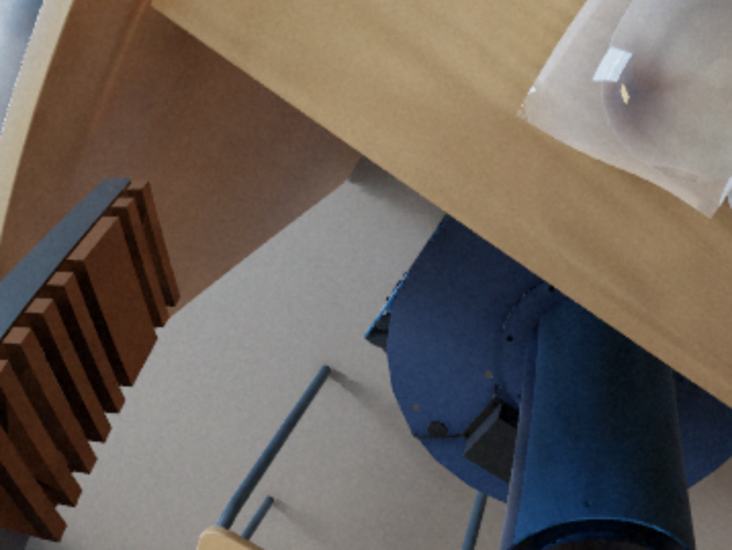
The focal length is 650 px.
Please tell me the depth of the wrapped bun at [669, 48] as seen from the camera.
around 6.4 inches

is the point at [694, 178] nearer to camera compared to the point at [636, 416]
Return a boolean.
true

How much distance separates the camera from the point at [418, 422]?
around 35.1 inches

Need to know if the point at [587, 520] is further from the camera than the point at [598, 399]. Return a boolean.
false

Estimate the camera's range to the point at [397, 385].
around 34.5 inches

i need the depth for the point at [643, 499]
around 16.8 inches

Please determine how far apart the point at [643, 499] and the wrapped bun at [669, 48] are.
around 14.6 inches

